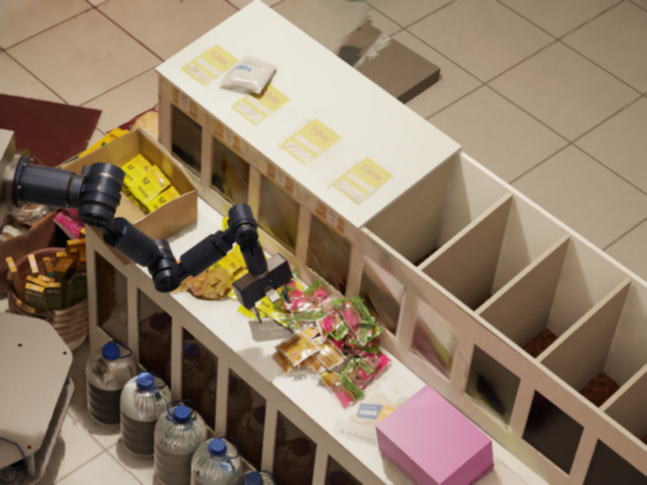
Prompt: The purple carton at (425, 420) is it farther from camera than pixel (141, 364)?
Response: nope

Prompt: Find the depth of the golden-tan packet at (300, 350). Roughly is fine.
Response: 4.5 m.

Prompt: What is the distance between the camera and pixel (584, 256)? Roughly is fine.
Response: Estimated at 4.3 m.

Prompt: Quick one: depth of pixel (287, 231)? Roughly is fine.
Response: Its depth is about 4.7 m.

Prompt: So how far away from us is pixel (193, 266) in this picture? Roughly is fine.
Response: I'd estimate 4.3 m.

